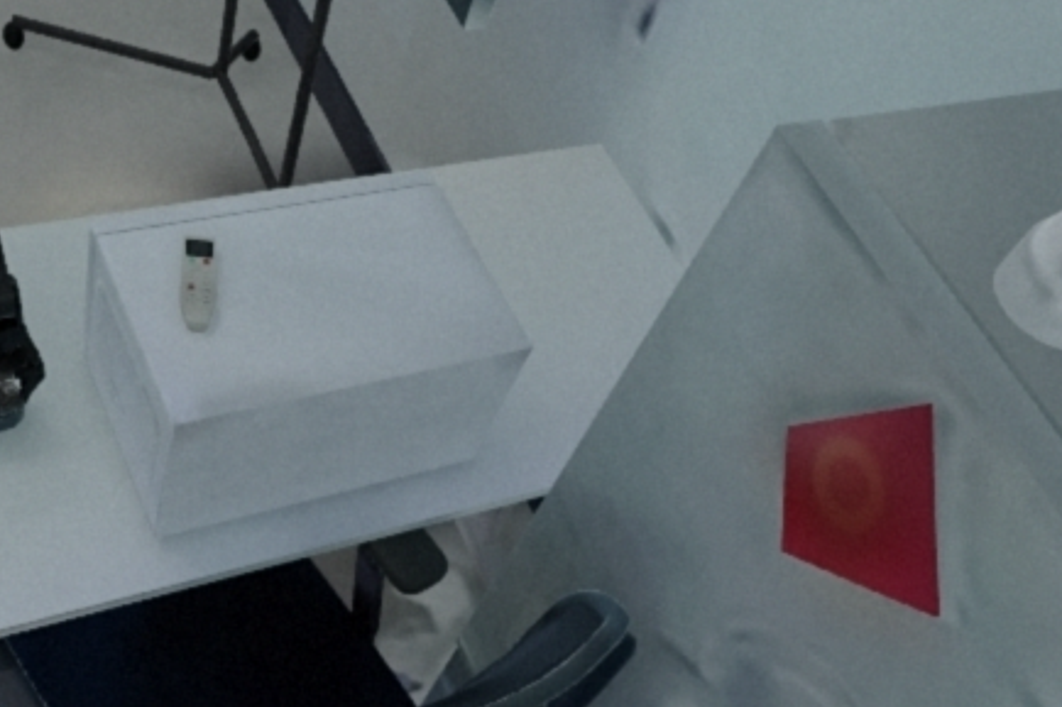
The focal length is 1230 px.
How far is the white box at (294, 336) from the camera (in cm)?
150.3
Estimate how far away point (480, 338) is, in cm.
145.4
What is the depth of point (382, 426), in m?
1.49
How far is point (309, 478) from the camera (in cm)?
152.7
